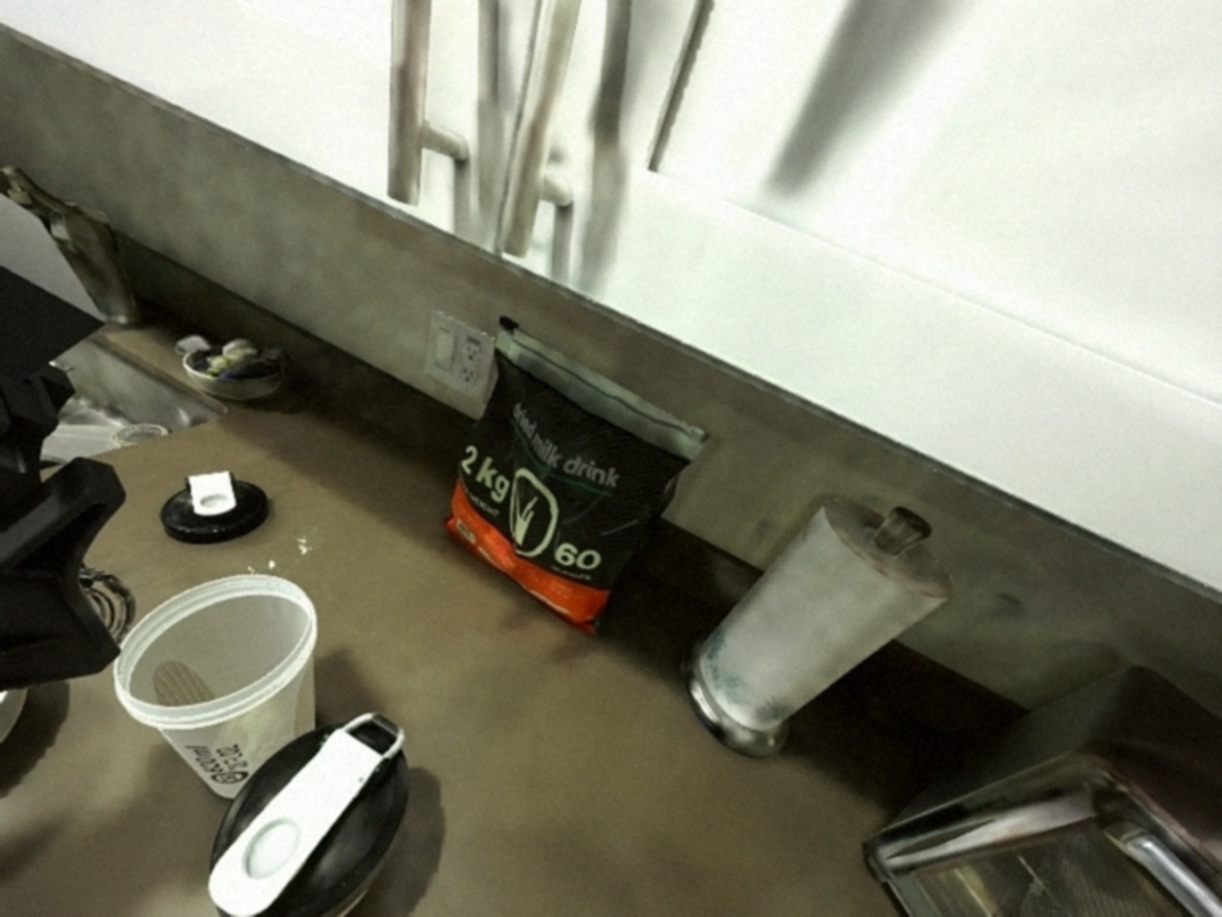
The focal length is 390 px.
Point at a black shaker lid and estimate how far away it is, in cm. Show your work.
Location: (196, 503)
Endpoints: (209, 474), (219, 542)
Size in the image = sqrt((219 - 209)^2 + (542 - 474)^2) = 69 px
True size: about 8.6 cm
Distance = focal length * true size / size in the image = 390 * 8.6 / 69 = 48.6 cm
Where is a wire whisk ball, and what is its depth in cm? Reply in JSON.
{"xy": [120, 588], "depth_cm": 19.9}
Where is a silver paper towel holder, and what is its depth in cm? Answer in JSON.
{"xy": [756, 742], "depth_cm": 48.2}
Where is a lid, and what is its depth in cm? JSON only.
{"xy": [320, 839], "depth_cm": 20.4}
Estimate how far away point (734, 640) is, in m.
0.474
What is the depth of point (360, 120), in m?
0.191
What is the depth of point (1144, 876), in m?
0.268
